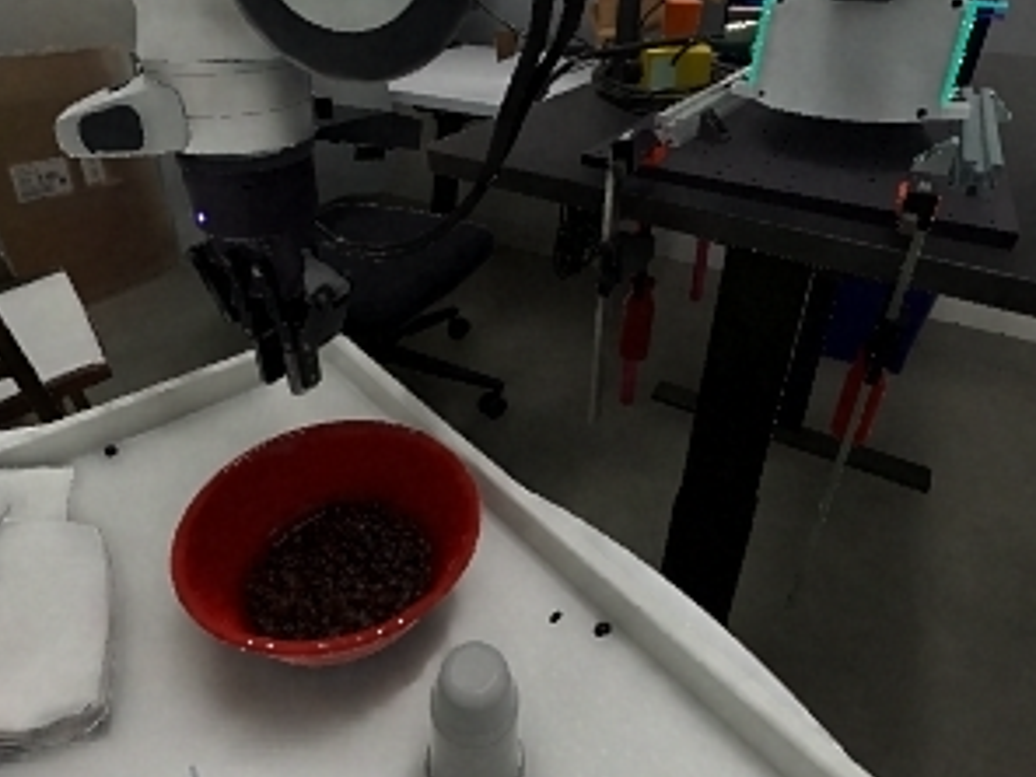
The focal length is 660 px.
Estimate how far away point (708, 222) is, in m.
0.48
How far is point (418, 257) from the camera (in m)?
1.44
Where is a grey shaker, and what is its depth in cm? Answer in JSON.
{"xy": [481, 771], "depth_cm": 27.2}
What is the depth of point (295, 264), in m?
0.40
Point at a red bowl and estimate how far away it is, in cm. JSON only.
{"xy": [211, 561], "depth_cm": 36.0}
